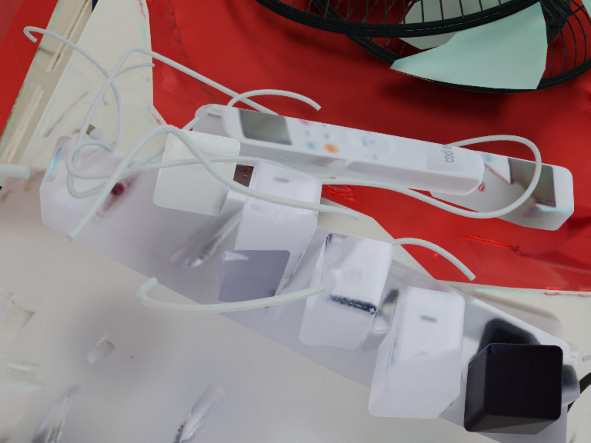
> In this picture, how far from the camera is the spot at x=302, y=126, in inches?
21.3
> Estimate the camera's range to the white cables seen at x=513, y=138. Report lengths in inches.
22.0
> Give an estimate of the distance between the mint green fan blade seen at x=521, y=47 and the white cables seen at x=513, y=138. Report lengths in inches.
2.3
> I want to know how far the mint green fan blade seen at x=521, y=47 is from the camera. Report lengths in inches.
22.4
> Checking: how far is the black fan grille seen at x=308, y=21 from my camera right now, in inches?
23.3
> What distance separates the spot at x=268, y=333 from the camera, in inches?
19.7
